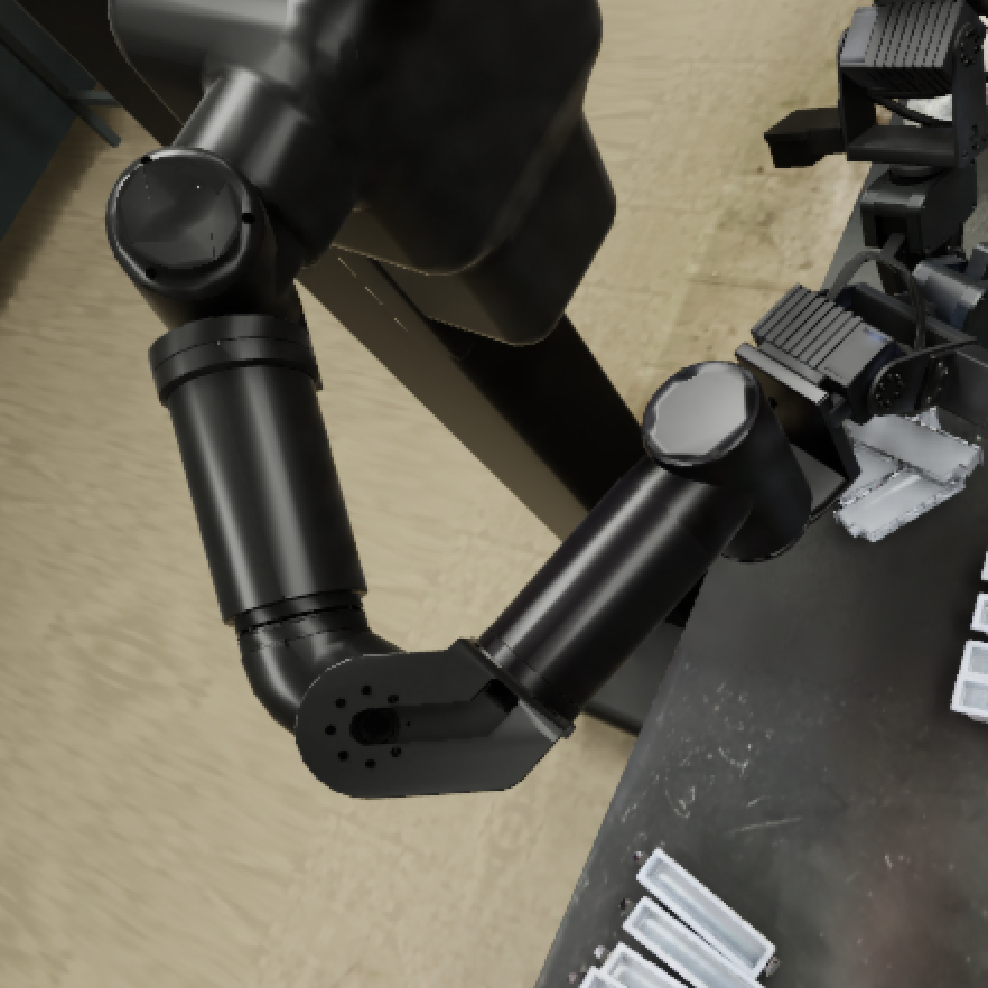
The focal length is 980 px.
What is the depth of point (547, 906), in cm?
194.4
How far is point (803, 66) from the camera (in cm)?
244.9
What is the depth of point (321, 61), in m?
0.55
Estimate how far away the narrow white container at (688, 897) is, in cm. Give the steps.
Actual span ≈ 15.6 cm
Edges: (636, 851), (773, 972)
Span in the image = √((773 − 636)² + (972 − 851)²) = 183 px
Distance = focal length × actual span ÷ span in the image = 980 × 15.6 ÷ 183 = 83.5 cm
